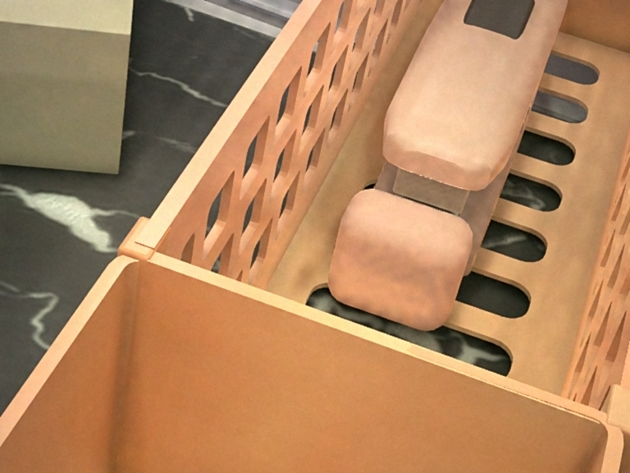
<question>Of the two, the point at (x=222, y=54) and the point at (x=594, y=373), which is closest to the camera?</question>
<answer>point at (x=594, y=373)</answer>
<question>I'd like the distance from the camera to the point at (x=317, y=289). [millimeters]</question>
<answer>349</answer>
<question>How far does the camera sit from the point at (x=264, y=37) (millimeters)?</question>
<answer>435</answer>
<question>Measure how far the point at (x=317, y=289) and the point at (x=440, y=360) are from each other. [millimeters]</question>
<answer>142</answer>
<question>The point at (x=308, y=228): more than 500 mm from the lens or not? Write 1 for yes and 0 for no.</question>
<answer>0</answer>
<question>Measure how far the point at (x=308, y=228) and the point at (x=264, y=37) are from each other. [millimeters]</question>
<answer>99</answer>
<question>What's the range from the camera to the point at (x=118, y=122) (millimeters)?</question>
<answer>358</answer>
